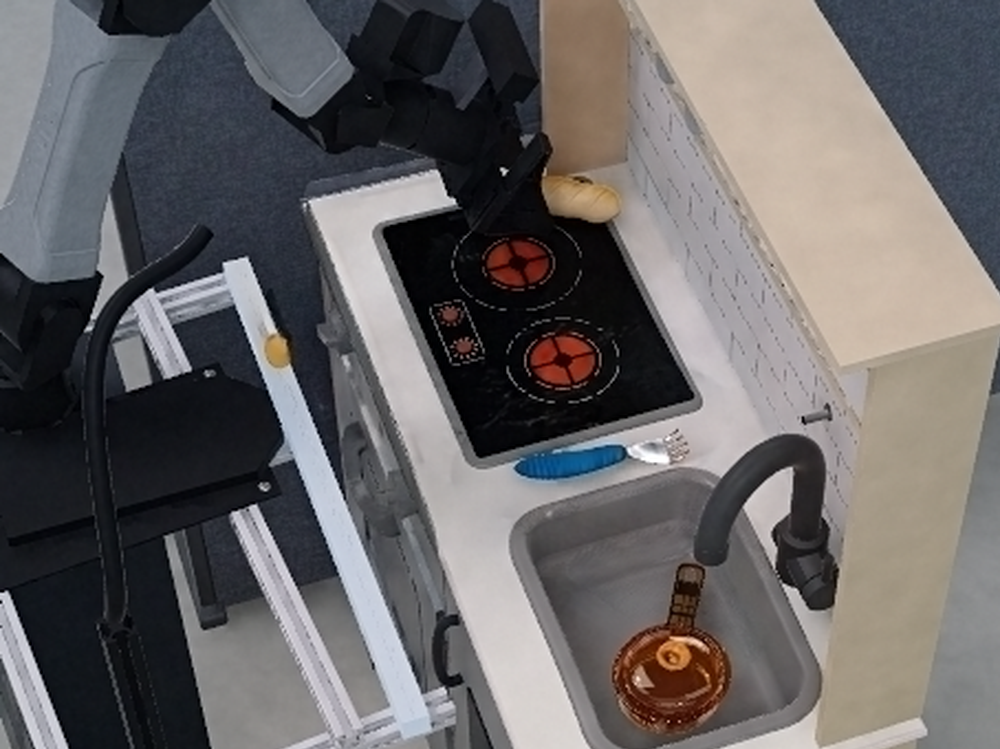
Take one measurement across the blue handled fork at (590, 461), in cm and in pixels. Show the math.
Actual size ≈ 13.3 cm
Endpoints: (519, 474), (686, 444)
Size in the image = √((686 − 519)² + (474 − 444)²) = 170 px
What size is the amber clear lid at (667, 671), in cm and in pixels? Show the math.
Actual size ≈ 8.6 cm
Endpoints: (615, 671), (730, 671)
Size in the image = 730 − 615 = 115 px
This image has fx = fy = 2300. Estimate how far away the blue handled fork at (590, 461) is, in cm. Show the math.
Distance from the camera = focal length × actual size / size in the image = 2300 × 13.3 / 170 = 179.9 cm
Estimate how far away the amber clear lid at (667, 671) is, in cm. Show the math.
Distance from the camera = focal length × actual size / size in the image = 2300 × 8.6 / 115 = 172.0 cm
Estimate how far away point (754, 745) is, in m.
1.626
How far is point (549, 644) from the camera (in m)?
1.671
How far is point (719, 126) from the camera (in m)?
1.408
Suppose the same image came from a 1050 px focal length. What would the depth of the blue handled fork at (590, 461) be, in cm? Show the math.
Distance from the camera = focal length × actual size / size in the image = 1050 × 13.3 / 170 = 82.1 cm
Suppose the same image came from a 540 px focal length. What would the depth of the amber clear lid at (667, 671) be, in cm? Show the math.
Distance from the camera = focal length × actual size / size in the image = 540 × 8.6 / 115 = 40.4 cm
